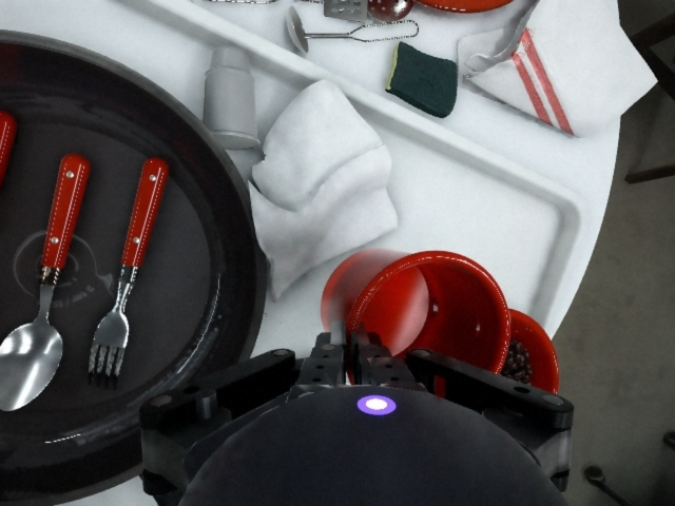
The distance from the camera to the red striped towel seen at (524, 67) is 35 cm.
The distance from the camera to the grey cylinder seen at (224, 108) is 29 cm.
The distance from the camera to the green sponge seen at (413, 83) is 36 cm.
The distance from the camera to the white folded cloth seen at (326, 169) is 31 cm.
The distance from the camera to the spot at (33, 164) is 29 cm.
